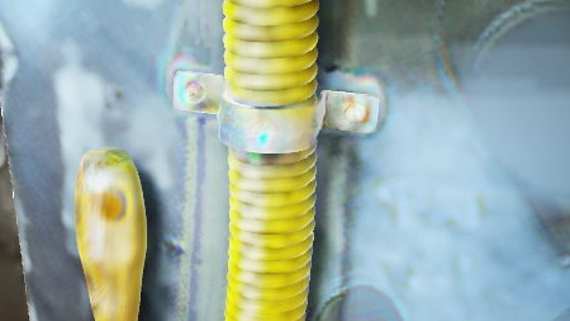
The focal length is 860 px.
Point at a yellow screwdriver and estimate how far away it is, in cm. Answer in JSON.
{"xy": [117, 251], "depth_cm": 26.0}
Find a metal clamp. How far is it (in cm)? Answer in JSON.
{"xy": [248, 136], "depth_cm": 22.3}
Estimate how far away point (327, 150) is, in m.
0.25
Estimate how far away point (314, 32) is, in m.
0.22
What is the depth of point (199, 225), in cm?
27.2
